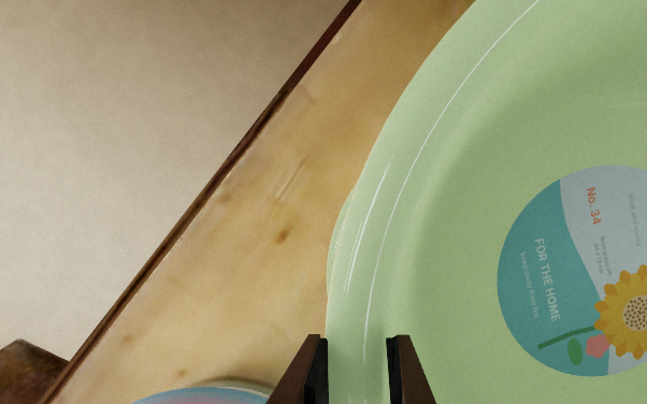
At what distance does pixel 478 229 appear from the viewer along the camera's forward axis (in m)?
0.277

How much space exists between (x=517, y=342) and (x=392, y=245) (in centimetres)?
18.5

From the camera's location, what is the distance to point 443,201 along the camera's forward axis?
10.36 inches

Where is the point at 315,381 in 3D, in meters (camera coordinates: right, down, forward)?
(-0.002, 0.050, 0.126)

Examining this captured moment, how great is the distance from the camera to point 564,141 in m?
0.271

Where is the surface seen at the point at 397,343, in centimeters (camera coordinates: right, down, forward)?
(2.5, 4.8, 14.9)

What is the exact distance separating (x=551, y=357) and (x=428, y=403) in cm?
21.8

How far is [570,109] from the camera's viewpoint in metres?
0.264

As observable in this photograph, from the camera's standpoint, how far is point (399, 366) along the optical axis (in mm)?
132

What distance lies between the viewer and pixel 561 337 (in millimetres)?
280

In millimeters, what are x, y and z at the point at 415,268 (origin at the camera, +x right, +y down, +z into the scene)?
(53, 38, 254)

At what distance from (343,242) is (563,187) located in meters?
0.187

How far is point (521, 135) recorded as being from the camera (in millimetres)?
268

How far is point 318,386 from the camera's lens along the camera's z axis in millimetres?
132

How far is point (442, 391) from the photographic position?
10.29 inches
